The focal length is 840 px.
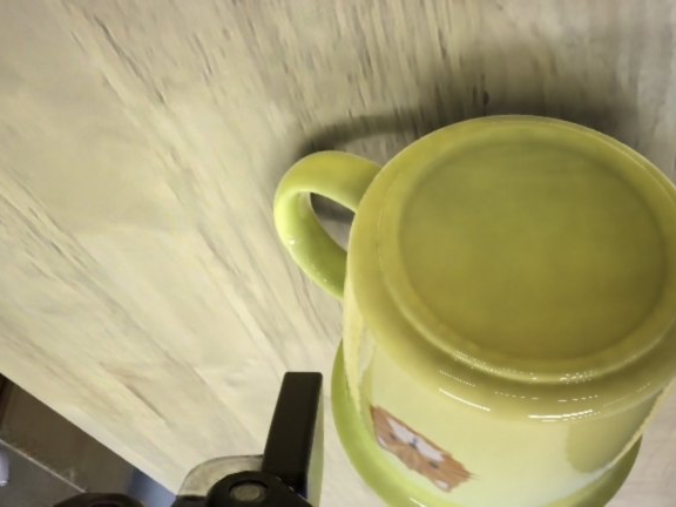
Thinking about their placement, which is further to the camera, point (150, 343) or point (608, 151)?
point (150, 343)

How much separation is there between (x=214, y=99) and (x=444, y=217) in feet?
0.24

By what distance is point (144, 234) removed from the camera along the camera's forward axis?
0.990 ft

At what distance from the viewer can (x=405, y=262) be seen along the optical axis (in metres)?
0.19

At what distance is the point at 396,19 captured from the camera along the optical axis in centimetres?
19.6

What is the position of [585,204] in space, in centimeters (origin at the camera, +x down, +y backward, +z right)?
(-1.2, -19.9, 5.8)

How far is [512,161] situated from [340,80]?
4.8 cm

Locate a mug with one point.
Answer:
[540,293]

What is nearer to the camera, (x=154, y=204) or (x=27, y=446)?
(x=154, y=204)

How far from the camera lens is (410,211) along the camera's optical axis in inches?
7.84

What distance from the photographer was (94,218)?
296 mm

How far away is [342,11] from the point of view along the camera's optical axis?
19.5 cm

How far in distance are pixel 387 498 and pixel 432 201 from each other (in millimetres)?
94

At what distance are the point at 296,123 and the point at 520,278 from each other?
8.2cm

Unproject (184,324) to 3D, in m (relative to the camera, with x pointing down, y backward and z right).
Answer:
(0.031, -0.372, -0.068)

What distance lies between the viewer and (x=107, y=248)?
0.32 meters

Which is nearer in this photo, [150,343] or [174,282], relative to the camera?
[174,282]

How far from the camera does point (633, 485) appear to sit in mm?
517
